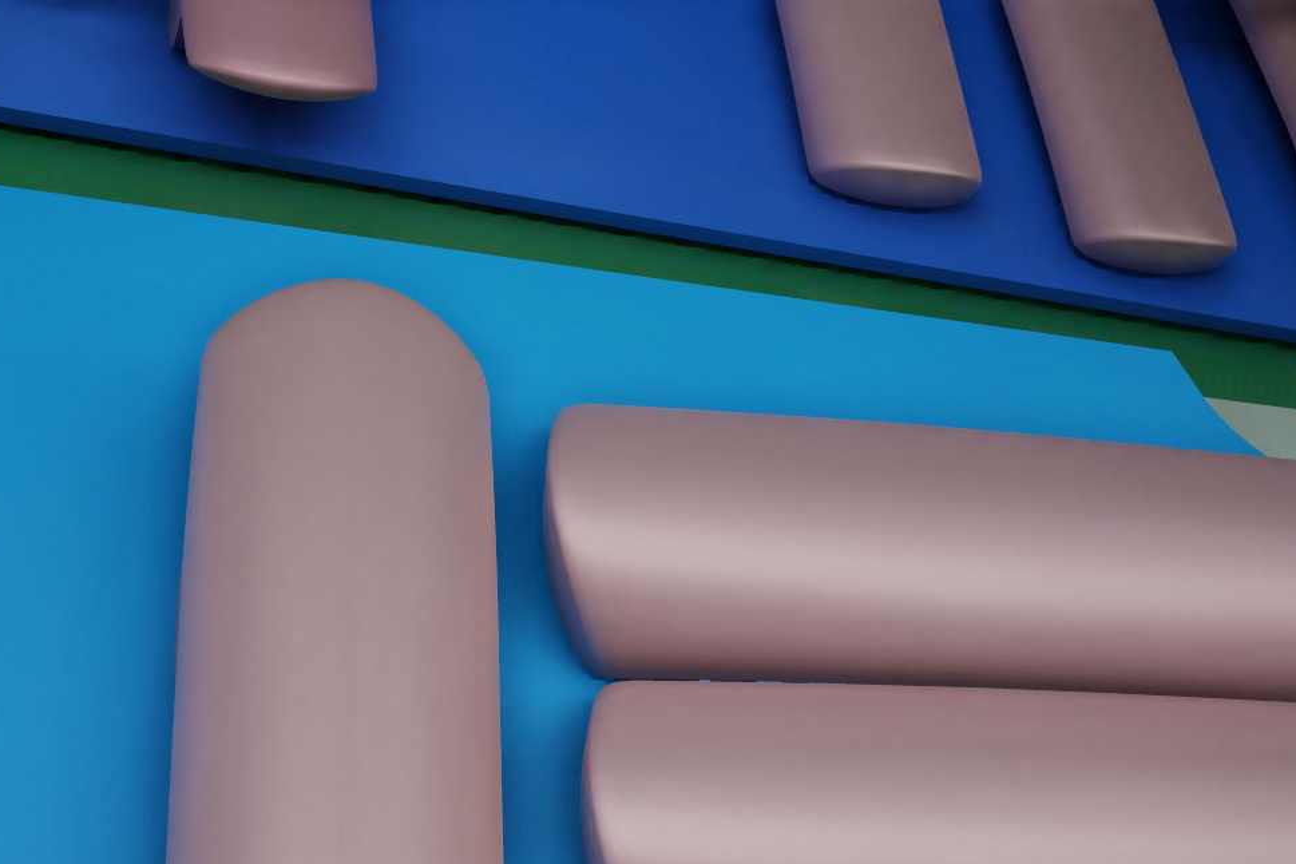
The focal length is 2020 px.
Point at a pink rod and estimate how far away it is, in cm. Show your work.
Pixel: (379, 611)
Opposite edges: (169, 781), (501, 781)
Size in pixels = 501 - 169 = 332 px
Physical size ≈ 2.6 cm
Depth = focal length × physical size / size in pixels = 2020 × 2.6 / 332 = 15.8 cm
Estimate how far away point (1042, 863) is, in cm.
17.6
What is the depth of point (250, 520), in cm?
16.4
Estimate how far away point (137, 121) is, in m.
0.277
